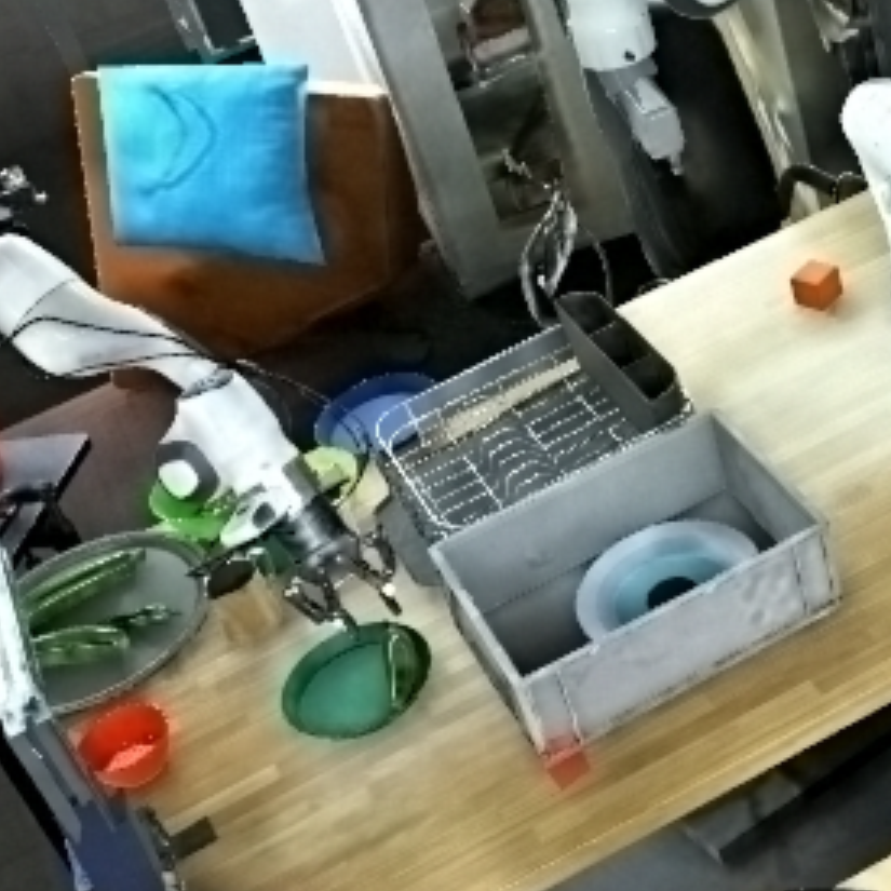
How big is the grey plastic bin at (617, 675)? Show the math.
Actual size ~ 43.4 cm
Edges: (476, 660), (806, 496)
Apparent size = sqrt((806 - 476)**2 + (660 - 496)**2) = 369 px
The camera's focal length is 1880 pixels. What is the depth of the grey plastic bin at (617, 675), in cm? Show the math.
Depth = focal length * actual size / apparent size = 1880 * 43.4 / 369 = 221.1 cm
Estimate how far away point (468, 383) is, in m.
2.538
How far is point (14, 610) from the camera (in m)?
1.768
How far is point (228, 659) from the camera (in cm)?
233.7
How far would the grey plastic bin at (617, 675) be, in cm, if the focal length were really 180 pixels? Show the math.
Depth = focal length * actual size / apparent size = 180 * 43.4 / 369 = 21.2 cm
